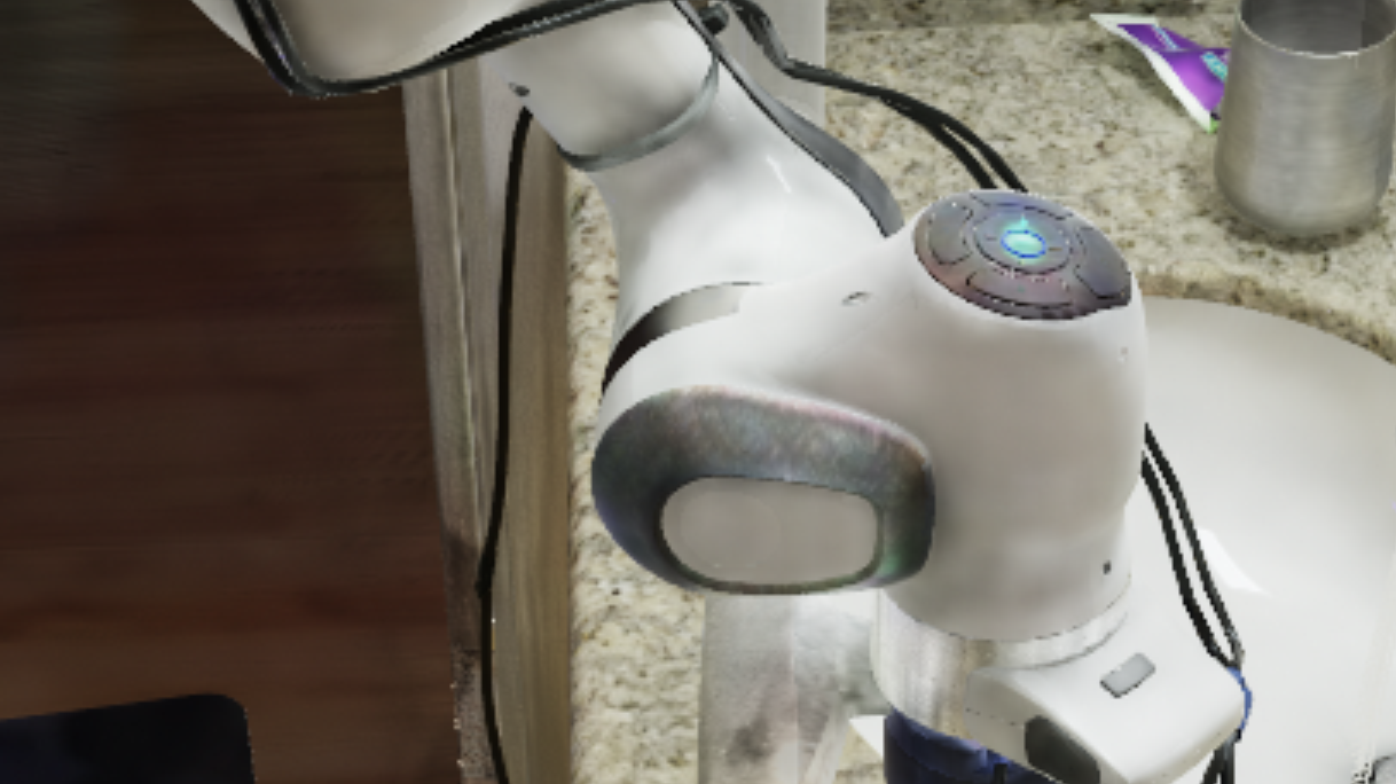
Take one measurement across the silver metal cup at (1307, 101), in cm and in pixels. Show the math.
Real size ~ 8.1 cm
Edges: (1224, 93), (1395, 110)
Size in pixels = sqrt((1395 - 1224)**2 + (110 - 93)**2) = 172 px
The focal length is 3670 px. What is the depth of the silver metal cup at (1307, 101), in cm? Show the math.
Depth = focal length * real size / size in pixels = 3670 * 8.1 / 172 = 172.8 cm
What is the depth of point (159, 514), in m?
3.061
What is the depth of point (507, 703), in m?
2.382
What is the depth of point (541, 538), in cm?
221.7
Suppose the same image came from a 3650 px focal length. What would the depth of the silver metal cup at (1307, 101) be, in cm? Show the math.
Depth = focal length * real size / size in pixels = 3650 * 8.1 / 172 = 171.9 cm
